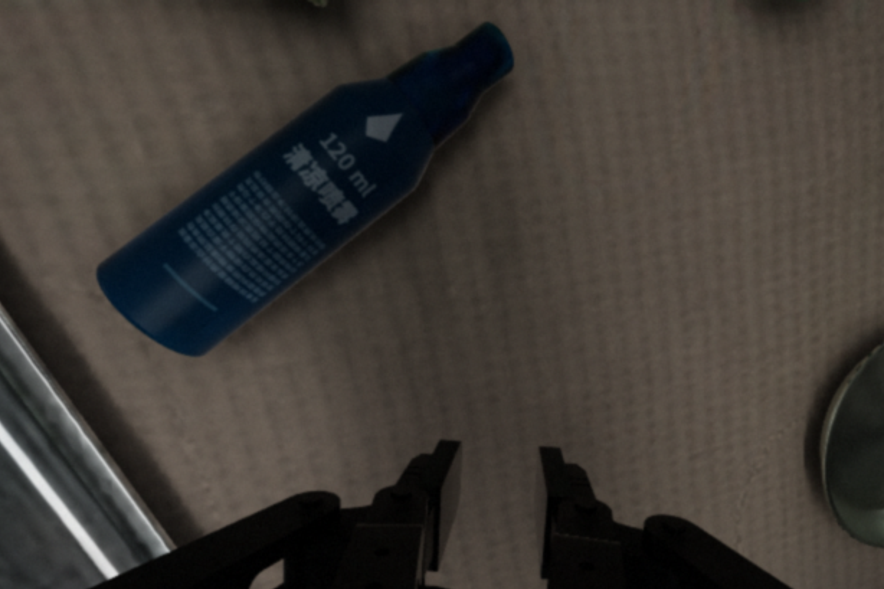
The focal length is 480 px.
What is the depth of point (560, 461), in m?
0.139
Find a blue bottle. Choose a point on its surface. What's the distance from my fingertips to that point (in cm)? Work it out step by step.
Where the fingertips would meet: pixel (497, 482), depth ≈ 14.8 cm
Blue bottle: pixel (304, 185), depth ≈ 15.3 cm
Ahead = object depth - fingertip depth = 15.3 - 14.8 = 0.5 cm
Right of the fingertips ≈ -6.1 cm
Down from the fingertips ≈ -9.2 cm
Distance = √(ahead² + right² + down²) = √(0.5² + (-6.1)² + (-9.2)²) = 11.0 cm
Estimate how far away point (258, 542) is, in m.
0.089
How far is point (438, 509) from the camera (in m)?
0.118
